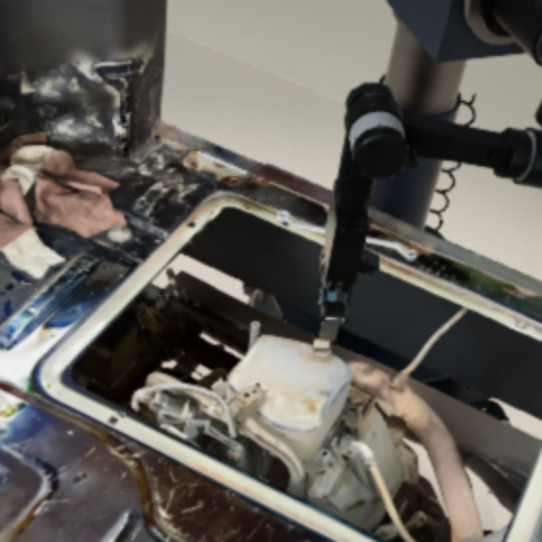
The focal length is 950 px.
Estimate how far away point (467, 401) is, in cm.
221.2
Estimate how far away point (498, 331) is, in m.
1.565
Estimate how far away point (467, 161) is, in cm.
108.7
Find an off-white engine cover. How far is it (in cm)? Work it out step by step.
Location: (306, 411)
Edges: (247, 352), (340, 423)
Size in the image = sqrt((340 - 247)**2 + (423 - 352)**2) = 117 px
Actual size ~ 17.2 cm
Distance = focal length * actual size / size in the image = 950 * 17.2 / 117 = 139.7 cm
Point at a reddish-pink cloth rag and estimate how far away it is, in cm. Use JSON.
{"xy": [6, 175], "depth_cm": 140.1}
